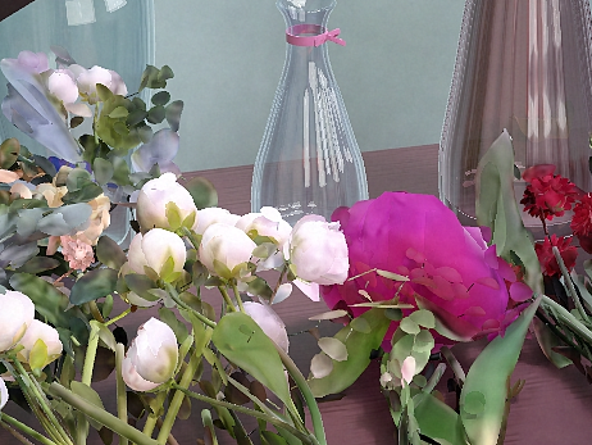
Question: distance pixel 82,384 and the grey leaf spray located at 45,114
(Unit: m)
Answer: 0.19

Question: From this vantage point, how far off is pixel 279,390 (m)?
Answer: 1.27

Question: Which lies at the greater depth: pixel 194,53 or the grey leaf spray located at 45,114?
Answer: pixel 194,53

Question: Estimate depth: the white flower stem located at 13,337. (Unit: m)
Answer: 1.27

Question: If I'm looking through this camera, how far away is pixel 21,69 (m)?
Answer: 1.45

